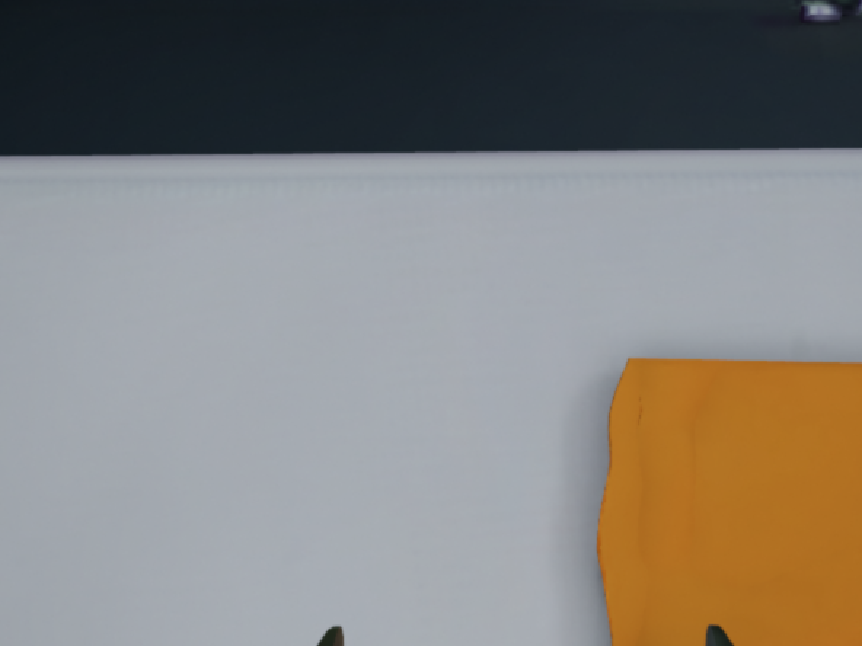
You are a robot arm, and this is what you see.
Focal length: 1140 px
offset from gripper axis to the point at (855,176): 9.6 cm to the right, 1.6 cm down
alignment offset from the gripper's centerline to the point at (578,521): 1.4 cm to the right, 7.1 cm down
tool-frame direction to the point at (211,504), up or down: down
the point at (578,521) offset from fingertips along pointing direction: 11.5 cm
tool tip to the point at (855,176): 22.5 cm
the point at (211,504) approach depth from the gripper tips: 11.9 cm
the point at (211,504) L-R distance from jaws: 7.6 cm to the left
